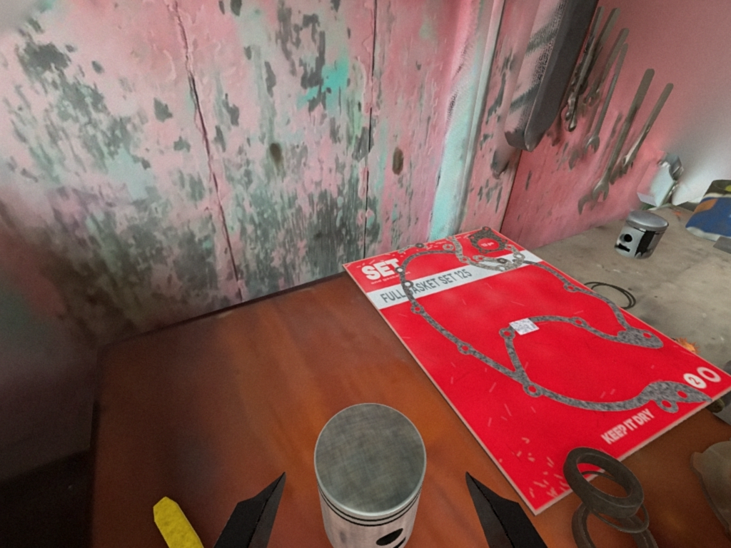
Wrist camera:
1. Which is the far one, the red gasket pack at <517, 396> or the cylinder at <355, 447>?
The red gasket pack.
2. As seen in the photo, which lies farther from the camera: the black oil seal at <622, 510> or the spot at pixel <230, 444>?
The spot at pixel <230, 444>.
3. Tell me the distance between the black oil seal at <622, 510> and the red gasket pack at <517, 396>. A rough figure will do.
4 inches.
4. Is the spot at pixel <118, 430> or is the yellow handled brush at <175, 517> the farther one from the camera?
The spot at pixel <118, 430>.
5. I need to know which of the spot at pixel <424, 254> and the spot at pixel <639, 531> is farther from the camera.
The spot at pixel <424, 254>.
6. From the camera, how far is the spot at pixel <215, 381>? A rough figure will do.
11 inches.
